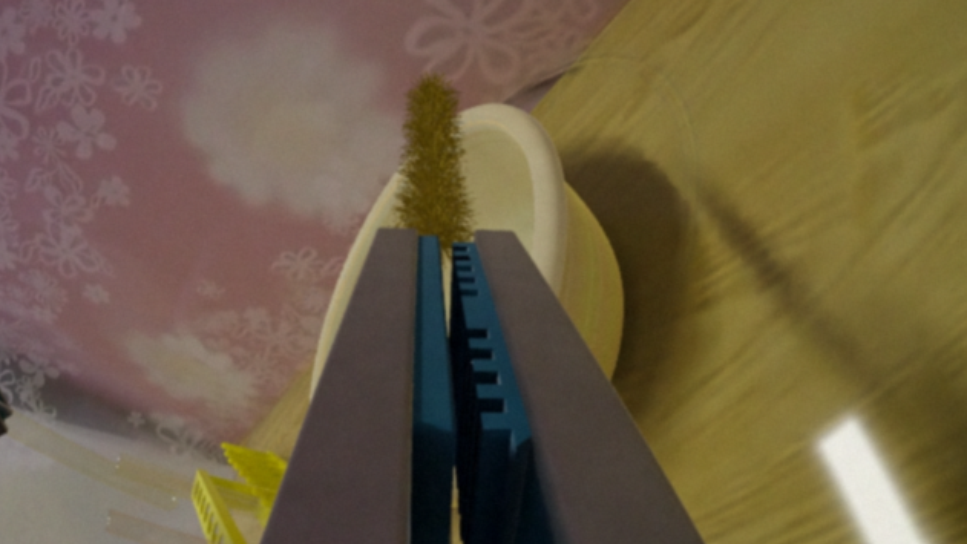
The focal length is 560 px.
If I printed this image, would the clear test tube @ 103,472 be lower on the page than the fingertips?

Yes.

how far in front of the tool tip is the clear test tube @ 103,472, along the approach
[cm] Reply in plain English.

The remaining forward travel before the fingers are even with the clear test tube @ 103,472 is 18.8 cm.

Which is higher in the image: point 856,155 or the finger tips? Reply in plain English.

Point 856,155 is higher in the image.

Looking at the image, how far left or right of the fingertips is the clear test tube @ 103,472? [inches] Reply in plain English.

Seen from the wrist camera, the clear test tube @ 103,472 is offset from the fingertips by 9.1 in to the left.

